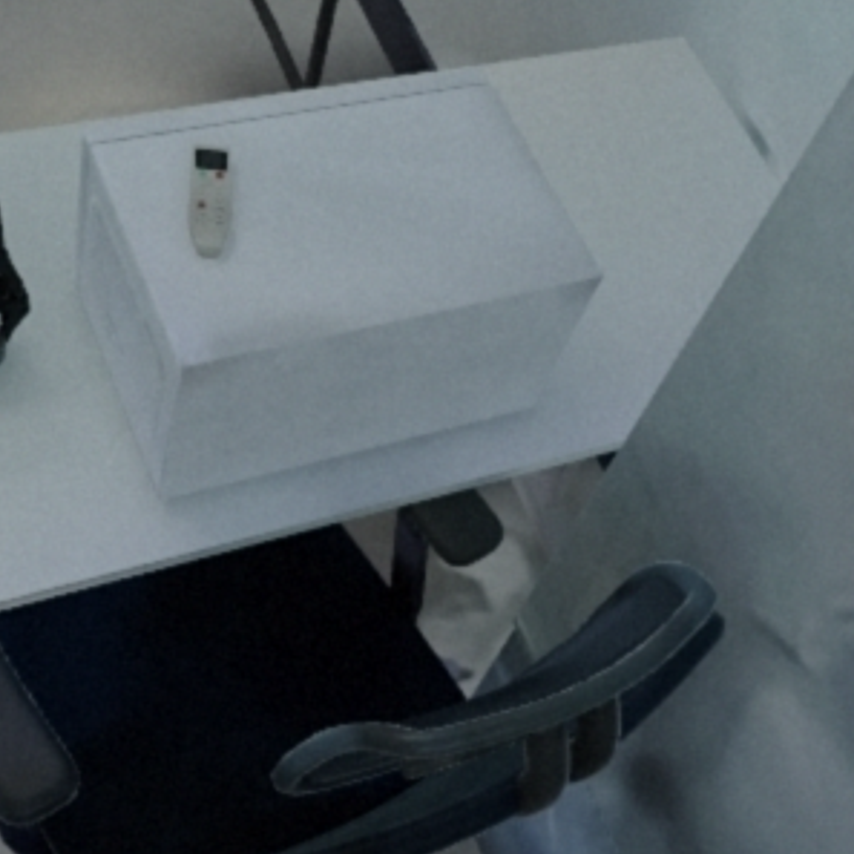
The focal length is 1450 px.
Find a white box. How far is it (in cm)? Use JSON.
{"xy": [470, 263], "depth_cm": 143.6}
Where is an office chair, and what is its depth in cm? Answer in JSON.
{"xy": [257, 720], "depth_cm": 166.8}
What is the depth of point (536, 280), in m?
1.44
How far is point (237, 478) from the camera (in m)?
1.53
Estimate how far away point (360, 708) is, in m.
1.70
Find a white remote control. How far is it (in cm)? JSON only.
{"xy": [214, 225], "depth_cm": 137.1}
